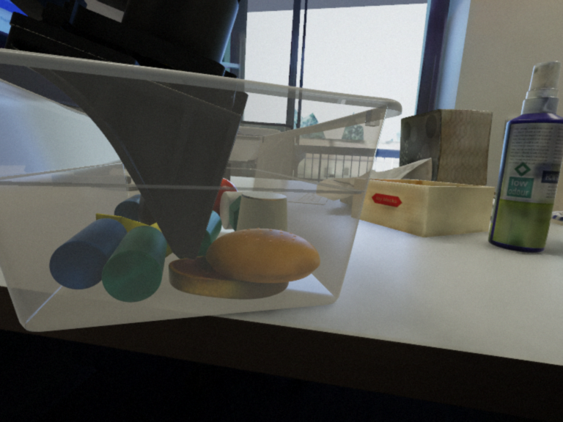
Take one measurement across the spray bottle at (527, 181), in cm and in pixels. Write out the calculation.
Real size ~ 14.0 cm
Endpoints: (516, 251), (539, 112)
Apparent size = sqrt((539 - 516)**2 + (251 - 112)**2) = 141 px
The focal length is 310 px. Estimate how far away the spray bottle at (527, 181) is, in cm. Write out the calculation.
Distance = focal length * real size / apparent size = 310 * 14.0 / 141 = 30.8 cm
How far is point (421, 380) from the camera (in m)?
0.148
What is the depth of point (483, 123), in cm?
54.9
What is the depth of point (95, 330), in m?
0.177
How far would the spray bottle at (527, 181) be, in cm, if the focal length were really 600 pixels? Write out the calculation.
Distance = focal length * real size / apparent size = 600 * 14.0 / 141 = 59.6 cm
